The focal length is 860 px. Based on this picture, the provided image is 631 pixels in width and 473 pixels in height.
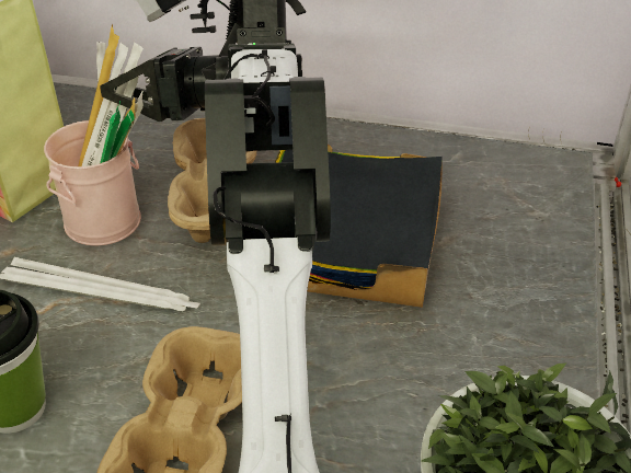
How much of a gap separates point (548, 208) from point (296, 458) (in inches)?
24.14

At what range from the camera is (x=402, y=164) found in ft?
3.473

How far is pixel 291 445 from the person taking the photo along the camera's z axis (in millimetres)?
594

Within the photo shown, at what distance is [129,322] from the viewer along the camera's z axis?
0.939m

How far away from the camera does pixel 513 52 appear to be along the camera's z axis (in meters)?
1.153

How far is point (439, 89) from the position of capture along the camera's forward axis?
47.84 inches

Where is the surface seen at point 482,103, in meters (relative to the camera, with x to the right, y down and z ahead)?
(0.238, -0.189, 1.214)

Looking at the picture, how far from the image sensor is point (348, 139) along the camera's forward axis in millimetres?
1198

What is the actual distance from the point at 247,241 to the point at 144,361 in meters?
0.324

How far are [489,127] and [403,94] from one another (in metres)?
0.133

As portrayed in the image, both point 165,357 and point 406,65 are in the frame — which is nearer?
point 165,357

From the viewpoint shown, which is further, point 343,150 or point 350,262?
point 343,150

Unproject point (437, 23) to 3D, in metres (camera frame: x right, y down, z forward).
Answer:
(0.165, -0.287, 1.152)

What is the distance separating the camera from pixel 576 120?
1.198 metres

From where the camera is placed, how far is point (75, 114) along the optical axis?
1242mm

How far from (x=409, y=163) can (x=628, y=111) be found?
322 millimetres

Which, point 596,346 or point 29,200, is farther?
point 29,200
